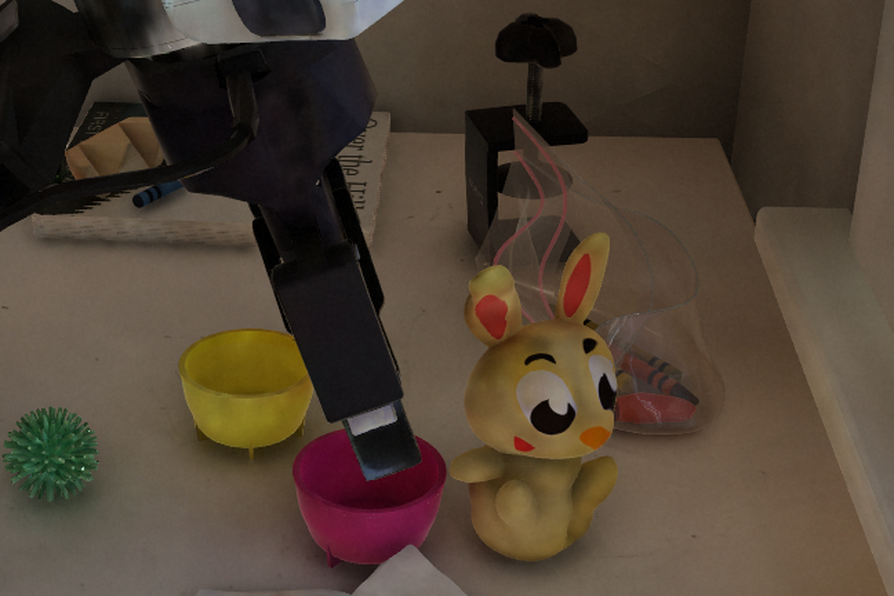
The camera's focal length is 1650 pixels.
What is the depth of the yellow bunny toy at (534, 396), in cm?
60.1
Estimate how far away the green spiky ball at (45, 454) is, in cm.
64.9
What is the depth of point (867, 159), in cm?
69.9
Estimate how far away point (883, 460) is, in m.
0.578
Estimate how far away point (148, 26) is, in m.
0.499
